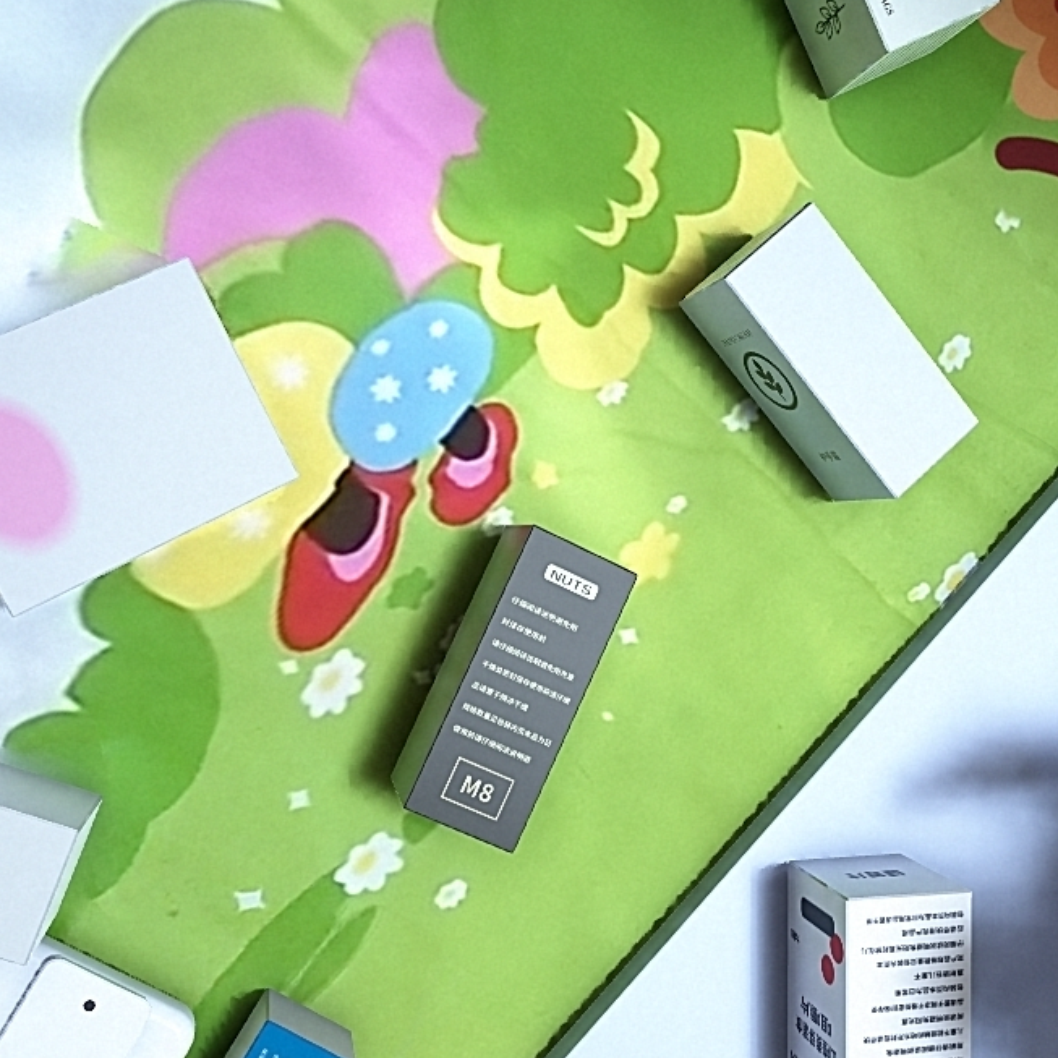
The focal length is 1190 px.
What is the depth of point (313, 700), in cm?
34.9
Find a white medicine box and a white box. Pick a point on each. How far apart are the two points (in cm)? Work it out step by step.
White medicine box: at (870, 1013), depth ≈ 33.1 cm
White box: at (867, 360), depth ≈ 34.1 cm
Gap across the image ≈ 18.4 cm
Depth gap = 34.1 - 33.1 = 1.0 cm
Straight-line distance = sqrt(gap across the image^2 + depth gap^2) = sqrt(18.4^2 + 1.0^2) = 18.4 cm
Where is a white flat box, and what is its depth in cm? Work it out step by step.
Location: (47, 506)
Edge pixels: (35, 319), (149, 551)
Size in pixels = sqrt((149 - 35)^2 + (551 - 319)^2) = 258 px
Actual size ≈ 6.4 cm
Distance from the camera = focal length * actual size / size in pixels = 1190 * 6.4 / 258 = 29.5 cm
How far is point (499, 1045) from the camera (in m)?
0.363
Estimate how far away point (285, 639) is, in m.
0.347
